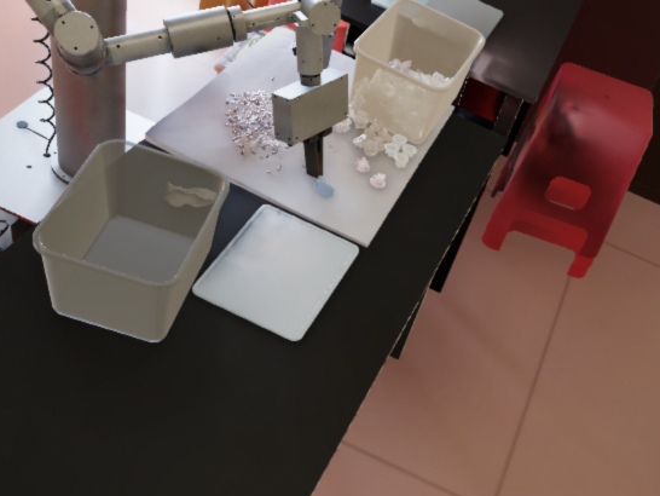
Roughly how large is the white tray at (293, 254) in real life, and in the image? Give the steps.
True span ≈ 18.9 cm
Edge pixels: (227, 245), (328, 296)
Span in pixels = √((328 - 227)² + (296 - 245)²) = 113 px
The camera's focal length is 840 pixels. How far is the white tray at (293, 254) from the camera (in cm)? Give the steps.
Depth = focal length · true span / span in pixels = 840 · 18.9 / 113 = 140.5 cm
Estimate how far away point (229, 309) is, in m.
1.302
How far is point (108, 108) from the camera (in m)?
1.876
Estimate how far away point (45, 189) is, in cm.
197.8
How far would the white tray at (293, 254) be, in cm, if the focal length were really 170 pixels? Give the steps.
Depth = focal length · true span / span in pixels = 170 · 18.9 / 113 = 28.4 cm
